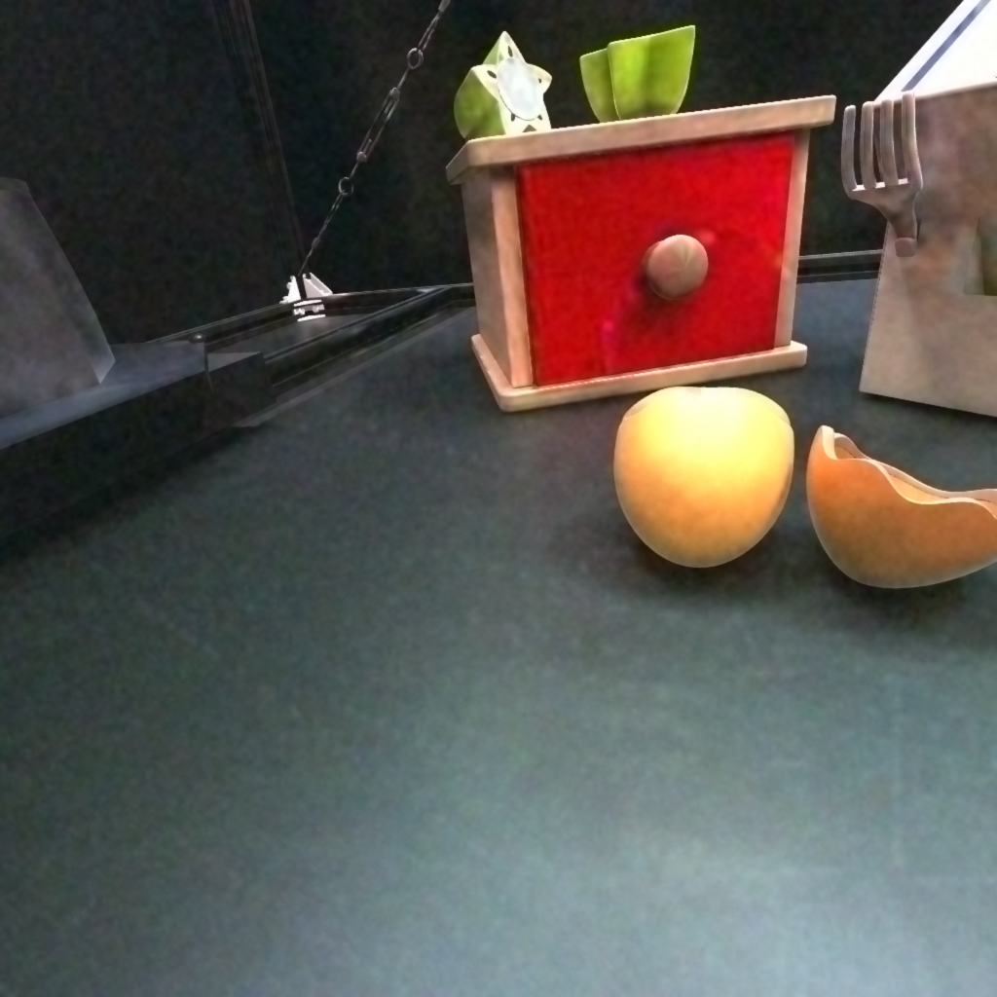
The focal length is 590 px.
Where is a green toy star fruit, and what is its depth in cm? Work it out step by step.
Location: (643, 81)
Edges: (585, 90), (690, 68)
Span in pixels = √((690 − 585)² + (90 − 68)²) = 107 px
True span ≈ 4.5 cm
Distance from the camera = focal length × true span / span in pixels = 590 × 4.5 / 107 = 24.8 cm
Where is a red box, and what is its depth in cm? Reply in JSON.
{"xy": [564, 263], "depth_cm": 24.5}
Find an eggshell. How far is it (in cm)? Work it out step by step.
Location: (697, 455)
Edges: (701, 567), (705, 387)
Span in pixels = √((705 − 701)² + (567 − 387)²) = 180 px
True span ≈ 4.1 cm
Distance from the camera = focal length × true span / span in pixels = 590 × 4.1 / 180 = 13.4 cm
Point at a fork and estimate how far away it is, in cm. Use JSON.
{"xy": [885, 195], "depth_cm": 18.8}
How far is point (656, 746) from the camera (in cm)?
10.2
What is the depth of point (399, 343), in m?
0.457
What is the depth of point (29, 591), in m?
0.175
